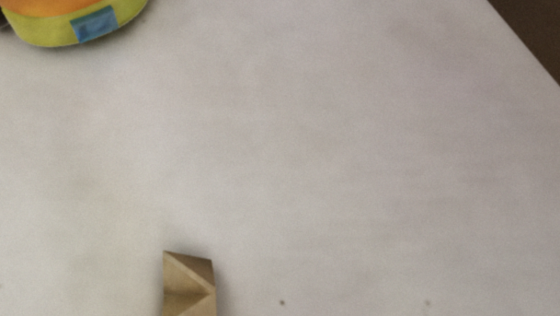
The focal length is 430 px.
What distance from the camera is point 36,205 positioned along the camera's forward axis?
0.582 feet

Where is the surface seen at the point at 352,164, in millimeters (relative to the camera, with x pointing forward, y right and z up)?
(221, 32, -4)

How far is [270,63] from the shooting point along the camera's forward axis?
0.233 metres

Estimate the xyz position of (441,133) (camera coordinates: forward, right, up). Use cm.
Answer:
(23.8, 7.5, 1.0)

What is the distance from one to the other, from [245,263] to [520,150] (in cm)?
14.7

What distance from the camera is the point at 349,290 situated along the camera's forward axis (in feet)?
0.647

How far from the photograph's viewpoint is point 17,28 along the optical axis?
0.189 m

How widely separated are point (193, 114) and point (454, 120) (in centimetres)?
13.0

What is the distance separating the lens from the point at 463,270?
0.698 ft

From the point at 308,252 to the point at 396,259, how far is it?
0.040m

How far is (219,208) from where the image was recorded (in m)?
0.197

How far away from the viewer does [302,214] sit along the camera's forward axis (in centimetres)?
20.6

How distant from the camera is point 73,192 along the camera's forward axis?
0.184m

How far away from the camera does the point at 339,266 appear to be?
0.657ft

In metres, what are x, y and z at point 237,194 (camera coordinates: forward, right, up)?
(0.202, -0.021, -0.018)

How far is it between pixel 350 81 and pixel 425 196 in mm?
68

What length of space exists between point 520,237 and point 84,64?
226 mm
